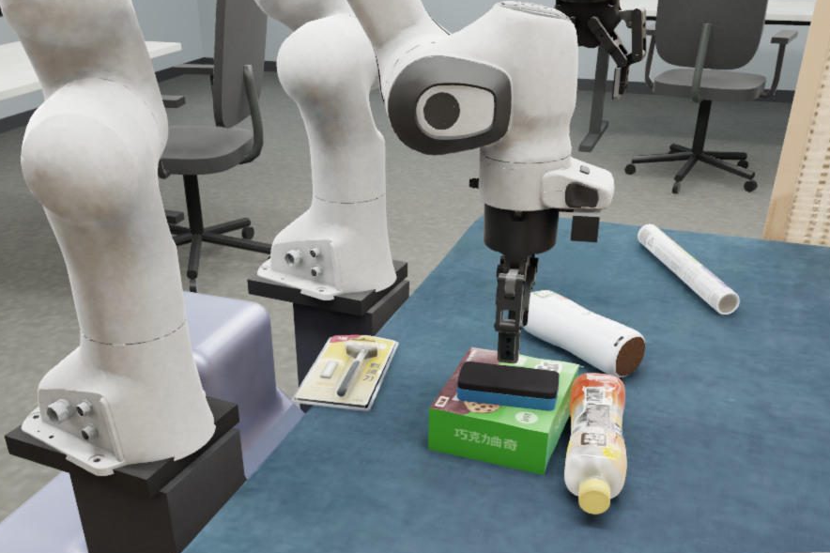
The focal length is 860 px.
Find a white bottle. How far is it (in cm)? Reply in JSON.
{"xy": [586, 335], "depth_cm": 111.9}
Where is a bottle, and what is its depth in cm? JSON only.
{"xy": [601, 460], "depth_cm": 86.2}
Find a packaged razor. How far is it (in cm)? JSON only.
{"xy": [340, 386], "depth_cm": 106.7}
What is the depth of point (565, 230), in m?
1.605
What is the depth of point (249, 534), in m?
0.855
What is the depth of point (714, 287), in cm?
128.5
